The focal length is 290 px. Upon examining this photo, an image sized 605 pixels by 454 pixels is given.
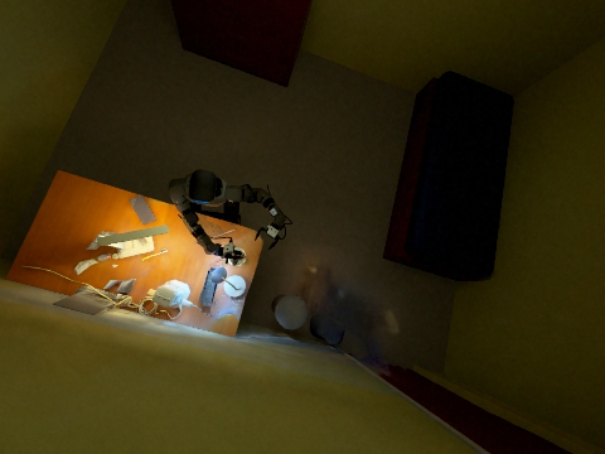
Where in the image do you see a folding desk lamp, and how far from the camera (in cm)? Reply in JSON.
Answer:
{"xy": [122, 245], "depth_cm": 153.5}

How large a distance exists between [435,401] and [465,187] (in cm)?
165.6

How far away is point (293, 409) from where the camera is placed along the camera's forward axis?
86.1 centimetres

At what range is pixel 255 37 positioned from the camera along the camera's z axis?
89.89 inches

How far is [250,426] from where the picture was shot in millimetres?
682

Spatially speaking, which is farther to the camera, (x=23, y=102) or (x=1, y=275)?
(x=23, y=102)

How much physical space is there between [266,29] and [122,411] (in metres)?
2.455

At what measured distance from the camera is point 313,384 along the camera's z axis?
3.859 ft

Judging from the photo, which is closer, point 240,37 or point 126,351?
point 126,351

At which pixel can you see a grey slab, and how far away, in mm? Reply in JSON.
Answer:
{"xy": [135, 202], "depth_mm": 1616}

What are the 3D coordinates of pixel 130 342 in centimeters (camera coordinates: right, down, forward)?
(-62.1, 41.5, 103.3)

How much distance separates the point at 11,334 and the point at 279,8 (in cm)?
226.1

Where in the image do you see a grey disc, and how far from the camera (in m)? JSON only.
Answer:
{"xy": [295, 312], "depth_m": 2.006}

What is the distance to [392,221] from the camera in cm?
272.3

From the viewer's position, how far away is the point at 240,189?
4.712ft

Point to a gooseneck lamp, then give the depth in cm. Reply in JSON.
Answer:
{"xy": [236, 284], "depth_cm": 164.4}

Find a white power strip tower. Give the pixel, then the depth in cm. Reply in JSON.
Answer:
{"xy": [169, 293], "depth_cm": 136.3}

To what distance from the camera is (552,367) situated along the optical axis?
1826 millimetres

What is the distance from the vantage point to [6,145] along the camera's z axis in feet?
6.071

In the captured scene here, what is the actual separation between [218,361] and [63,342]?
50.1cm

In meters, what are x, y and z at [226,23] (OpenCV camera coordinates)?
(-0.588, -1.557, 2.223)

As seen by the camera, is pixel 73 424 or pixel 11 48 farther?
pixel 11 48
